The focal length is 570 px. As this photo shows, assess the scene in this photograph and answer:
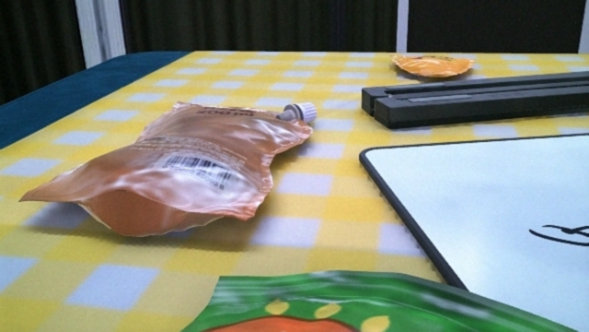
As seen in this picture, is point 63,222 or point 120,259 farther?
point 63,222

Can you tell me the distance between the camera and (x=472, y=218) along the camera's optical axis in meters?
0.254

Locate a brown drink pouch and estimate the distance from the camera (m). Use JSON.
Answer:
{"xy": [191, 178], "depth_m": 0.248}

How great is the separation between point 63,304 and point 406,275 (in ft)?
0.404

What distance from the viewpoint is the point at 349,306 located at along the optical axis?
0.162 m

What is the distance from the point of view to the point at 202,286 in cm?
21.6

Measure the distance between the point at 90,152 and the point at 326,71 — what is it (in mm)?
283

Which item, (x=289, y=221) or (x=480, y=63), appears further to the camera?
(x=480, y=63)

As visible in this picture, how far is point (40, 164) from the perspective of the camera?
1.118ft

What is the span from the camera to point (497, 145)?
0.344 metres

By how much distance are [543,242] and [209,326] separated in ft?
0.479

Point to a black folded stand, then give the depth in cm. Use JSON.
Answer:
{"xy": [517, 99], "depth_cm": 40.1}

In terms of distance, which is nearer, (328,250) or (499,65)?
(328,250)

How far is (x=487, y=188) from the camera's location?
0.284 metres

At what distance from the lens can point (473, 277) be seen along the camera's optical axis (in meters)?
0.210

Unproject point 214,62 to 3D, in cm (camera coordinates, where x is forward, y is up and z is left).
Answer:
(63.0, 11.4, 8.8)

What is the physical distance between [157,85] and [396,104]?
0.244 metres

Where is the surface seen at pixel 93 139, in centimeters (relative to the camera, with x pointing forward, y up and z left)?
(38.3, 1.8, 13.5)

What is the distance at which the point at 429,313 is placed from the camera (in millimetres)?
163
